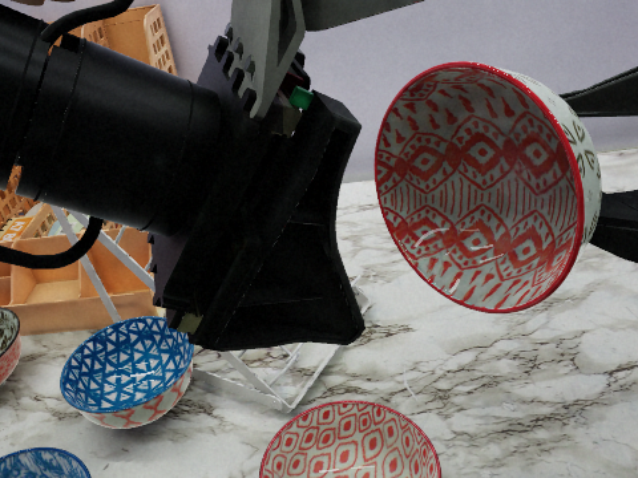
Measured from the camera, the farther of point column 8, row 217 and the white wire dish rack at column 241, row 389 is point column 8, row 217.
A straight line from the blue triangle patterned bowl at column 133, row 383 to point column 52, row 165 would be 407 millimeters long.
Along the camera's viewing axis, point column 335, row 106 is 182 millimeters out.
